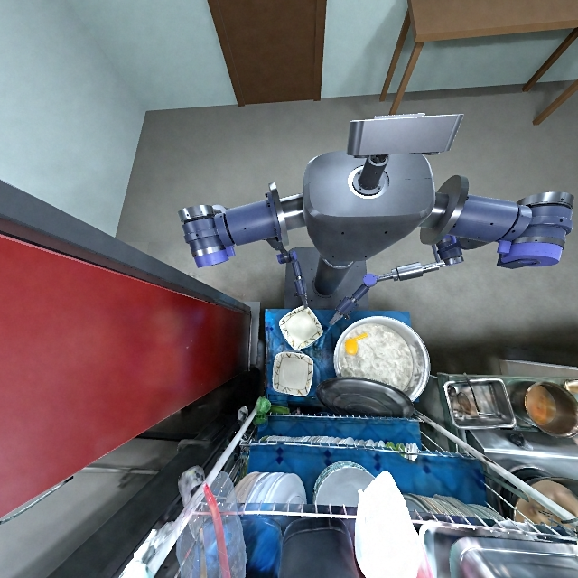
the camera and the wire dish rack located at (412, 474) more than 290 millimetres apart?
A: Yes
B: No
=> A
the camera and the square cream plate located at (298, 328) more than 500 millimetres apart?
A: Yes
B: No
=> A
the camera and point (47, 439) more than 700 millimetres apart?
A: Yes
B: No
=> B
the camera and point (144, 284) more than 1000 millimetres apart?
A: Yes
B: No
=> B
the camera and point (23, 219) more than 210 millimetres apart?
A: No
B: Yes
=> B
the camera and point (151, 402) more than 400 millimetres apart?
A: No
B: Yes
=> B
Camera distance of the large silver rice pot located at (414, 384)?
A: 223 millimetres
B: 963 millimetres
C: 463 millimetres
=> B
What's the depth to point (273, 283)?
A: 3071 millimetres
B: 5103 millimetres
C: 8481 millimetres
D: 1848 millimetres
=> D
